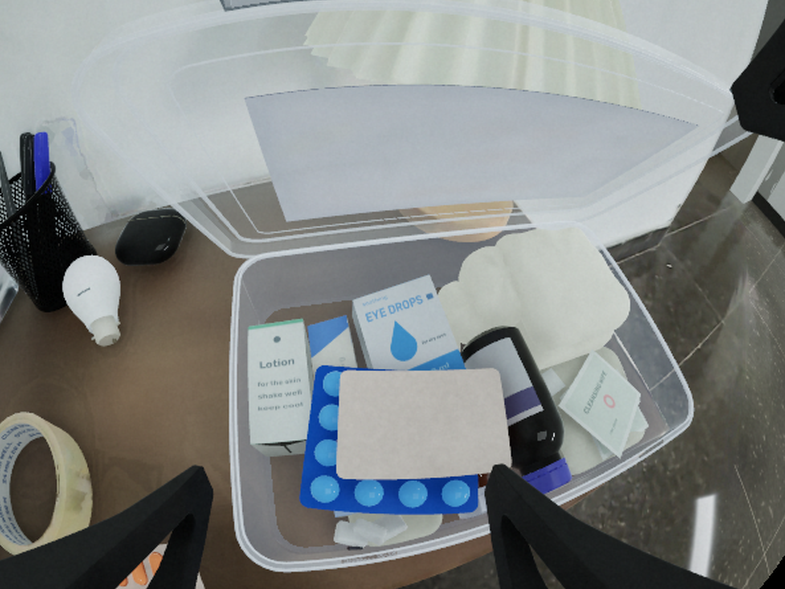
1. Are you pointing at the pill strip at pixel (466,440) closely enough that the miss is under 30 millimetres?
No
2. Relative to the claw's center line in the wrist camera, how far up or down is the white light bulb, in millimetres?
Up by 15 millimetres
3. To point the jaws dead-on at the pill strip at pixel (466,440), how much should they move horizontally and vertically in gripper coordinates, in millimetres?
Right by 48 millimetres, then down by 20 millimetres
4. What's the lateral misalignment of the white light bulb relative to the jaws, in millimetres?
Left by 175 millimetres
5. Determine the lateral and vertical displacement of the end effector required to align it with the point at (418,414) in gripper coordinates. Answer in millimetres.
Right by 28 millimetres, then down by 13 millimetres
